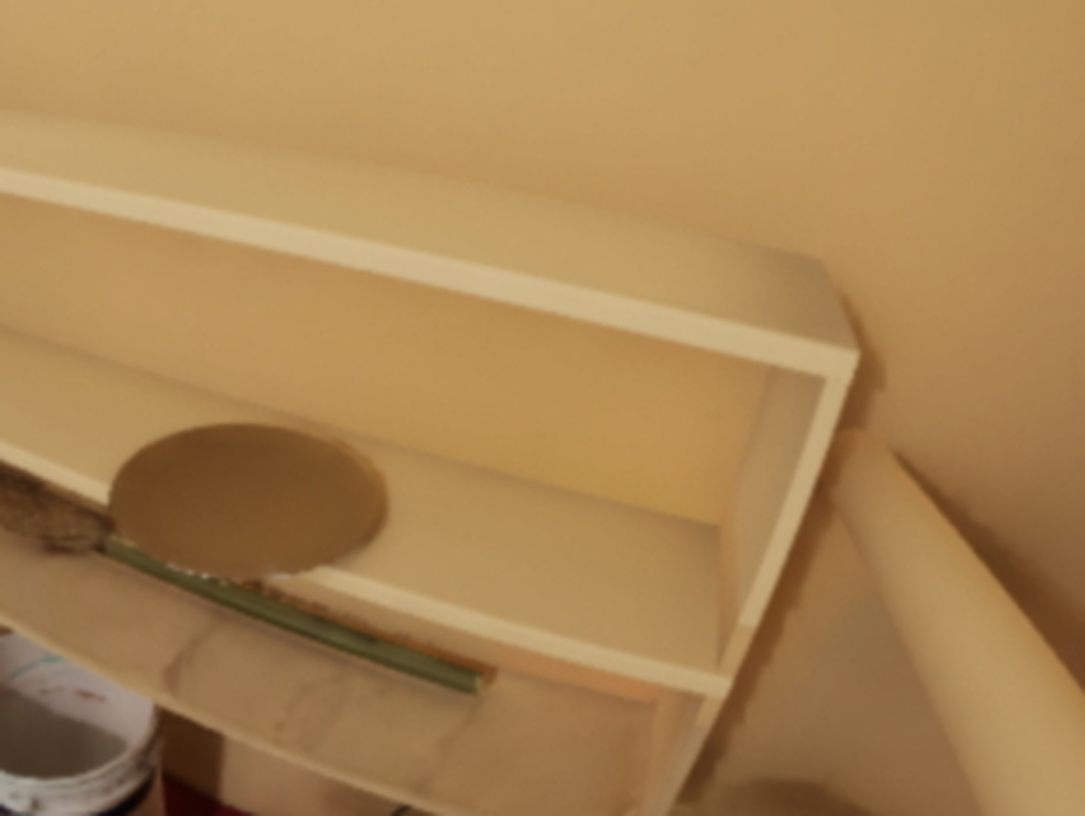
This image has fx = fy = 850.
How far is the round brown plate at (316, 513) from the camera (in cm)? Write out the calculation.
Real span ≈ 25.4 cm
Edges: (109, 502), (377, 502)
Span in the image = 377 - 109 = 268 px
Depth = focal length × real span / span in the image = 850 × 25.4 / 268 = 80.6 cm
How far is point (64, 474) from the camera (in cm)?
79.5
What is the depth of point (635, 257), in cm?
64.1
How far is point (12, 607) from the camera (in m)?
0.961
